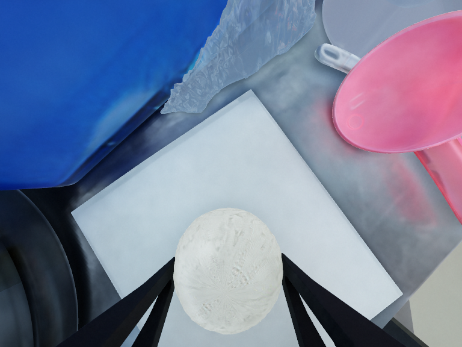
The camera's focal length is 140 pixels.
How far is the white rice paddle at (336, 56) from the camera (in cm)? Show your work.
Real size: about 2.2 cm
Opposite edges: (332, 67), (340, 48)
Apparent size = sqrt((340 - 332)^2 + (67 - 48)^2) = 21 px
Depth = focal length * real size / apparent size = 140 * 2.2 / 21 = 14.7 cm
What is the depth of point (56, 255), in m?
0.137
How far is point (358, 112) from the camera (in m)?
0.160
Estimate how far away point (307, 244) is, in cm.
14.9
